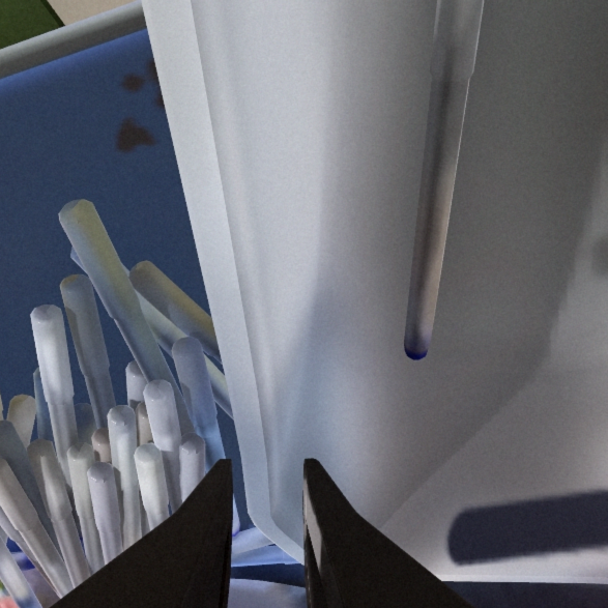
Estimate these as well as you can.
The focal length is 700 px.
How big is the gap between the gripper tips and the pen at x=105, y=475 (m)? Just the number.
0.129
How big is the gap between the gripper tips and the spot at x=421, y=383 (m)? Just the number.
0.103
How big is the gap between the gripper tips and the spot at x=429, y=38 (m)? Just the number.
0.113
How big is the gap between the gripper tips and the spot at x=465, y=56 (m)? Just the number.
0.109
